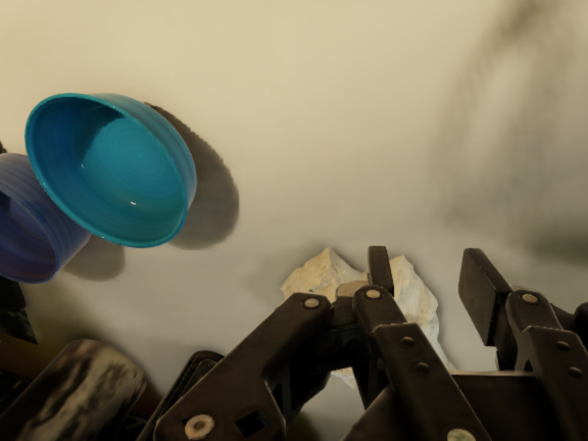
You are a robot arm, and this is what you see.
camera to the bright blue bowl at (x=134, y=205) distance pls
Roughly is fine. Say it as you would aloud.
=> Thirteen inches
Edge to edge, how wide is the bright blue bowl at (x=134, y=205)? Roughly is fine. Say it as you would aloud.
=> Five inches
